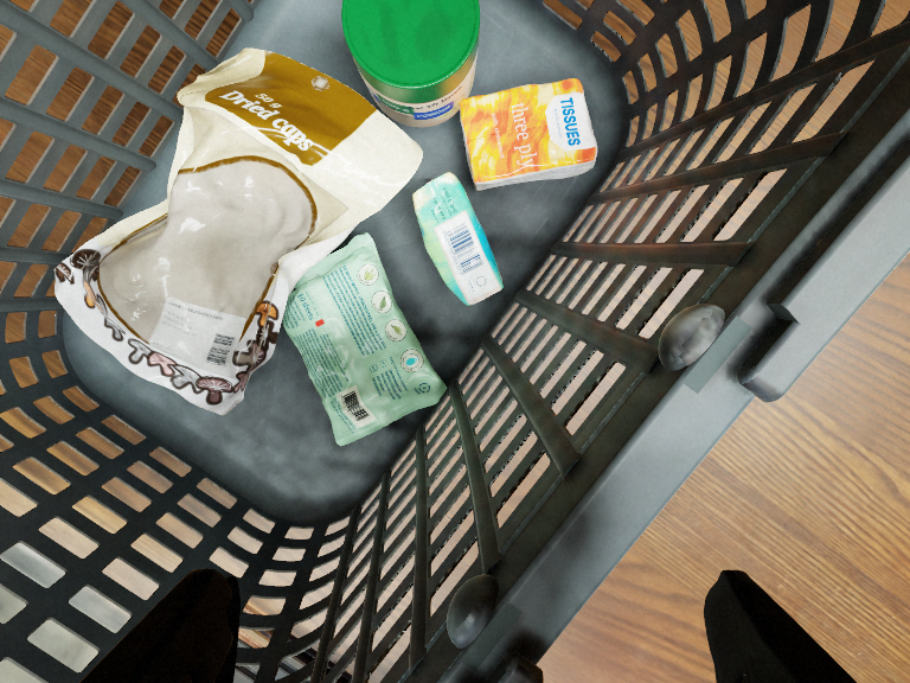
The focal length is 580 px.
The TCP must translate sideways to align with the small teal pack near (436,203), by 1.2 centimetres to the left.
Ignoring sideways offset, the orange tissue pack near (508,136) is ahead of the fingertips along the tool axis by 28.5 centimetres.
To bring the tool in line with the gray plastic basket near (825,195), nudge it right.
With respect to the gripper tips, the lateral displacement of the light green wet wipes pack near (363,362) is 5.9 centimetres to the left.
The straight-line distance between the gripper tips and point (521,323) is 22.2 centimetres.
